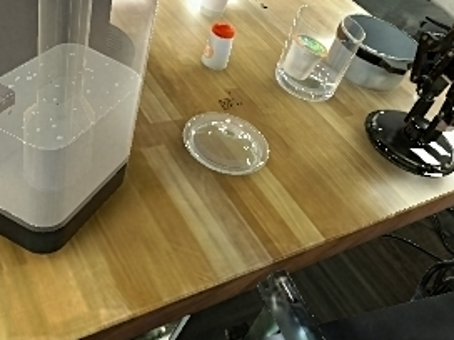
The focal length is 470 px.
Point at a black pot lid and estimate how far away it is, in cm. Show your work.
Position in the image: (384, 127)
Edges: (377, 110), (443, 176)
Apparent size = √((443 − 377)² + (176 − 110)²) = 93 px
True size ≈ 11.6 cm
Distance = focal length × true size / apparent size = 470 × 11.6 / 93 = 58.6 cm
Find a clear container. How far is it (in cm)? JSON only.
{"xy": [311, 37], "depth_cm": 56.1}
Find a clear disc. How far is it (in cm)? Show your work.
Position in the image: (244, 142)
Edges: (186, 124), (265, 163)
Apparent size = √((265 − 186)² + (163 − 124)²) = 88 px
True size ≈ 9.2 cm
Distance = focal length × true size / apparent size = 470 × 9.2 / 88 = 49.1 cm
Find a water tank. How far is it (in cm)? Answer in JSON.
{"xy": [34, 120], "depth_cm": 26.7}
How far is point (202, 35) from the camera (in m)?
0.669
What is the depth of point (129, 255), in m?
0.378
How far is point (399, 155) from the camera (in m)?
0.546
